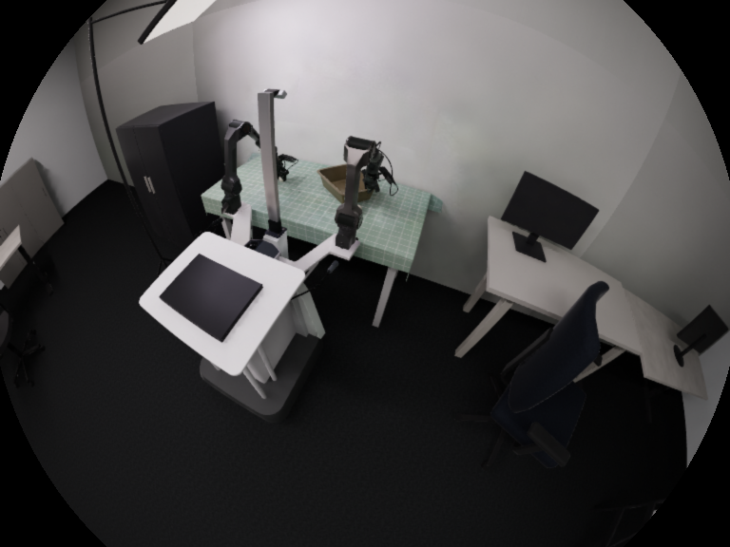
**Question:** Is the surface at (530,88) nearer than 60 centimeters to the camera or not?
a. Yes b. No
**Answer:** b.

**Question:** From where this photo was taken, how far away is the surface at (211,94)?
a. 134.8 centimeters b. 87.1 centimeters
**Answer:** a.

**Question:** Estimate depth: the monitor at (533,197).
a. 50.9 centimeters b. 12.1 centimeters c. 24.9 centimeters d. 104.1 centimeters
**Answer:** d.

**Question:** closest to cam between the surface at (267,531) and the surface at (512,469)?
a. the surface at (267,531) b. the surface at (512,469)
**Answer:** a.

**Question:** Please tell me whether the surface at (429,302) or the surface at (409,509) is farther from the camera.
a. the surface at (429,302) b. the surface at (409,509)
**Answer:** a.

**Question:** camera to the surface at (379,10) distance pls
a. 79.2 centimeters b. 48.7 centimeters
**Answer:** a.

